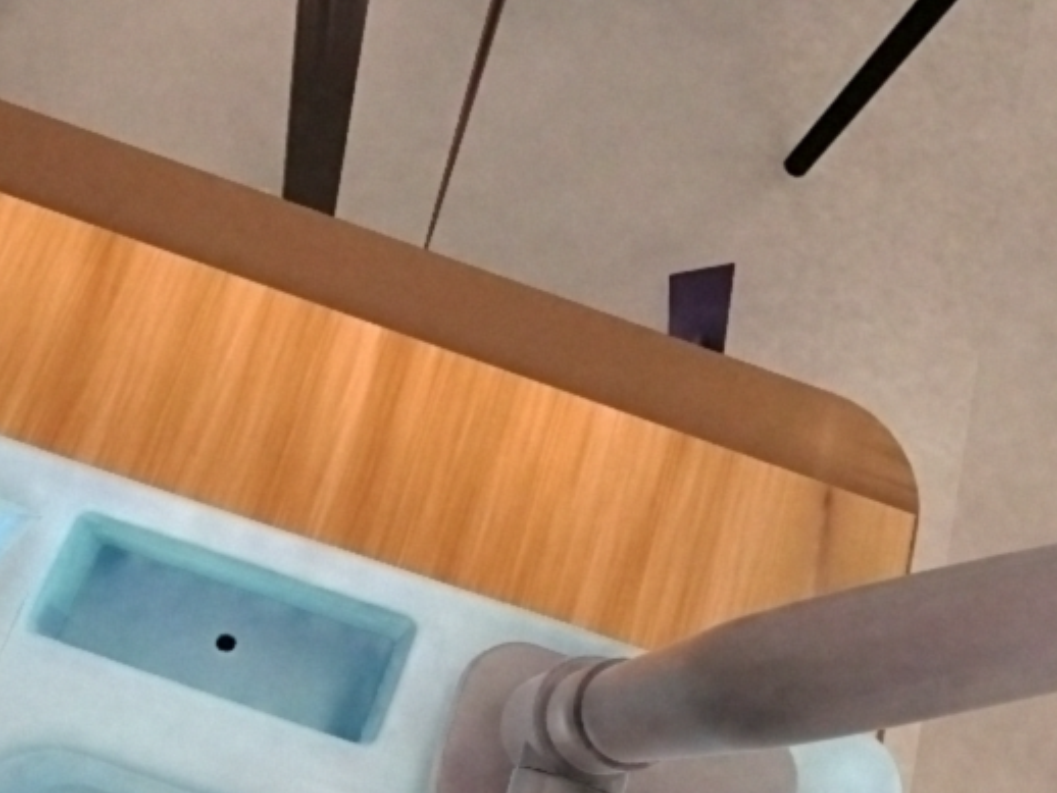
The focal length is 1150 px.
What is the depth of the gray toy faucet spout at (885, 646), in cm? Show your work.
True size ≈ 1.9 cm
Edge pixels: (872, 583), (903, 725)
Size in the image = sqrt((903 - 872)^2 + (725 - 583)^2) = 145 px
Distance = focal length * true size / size in the image = 1150 * 1.9 / 145 = 15.1 cm
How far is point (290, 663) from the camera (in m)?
0.331
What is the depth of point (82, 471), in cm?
30.4
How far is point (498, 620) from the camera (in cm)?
30.4
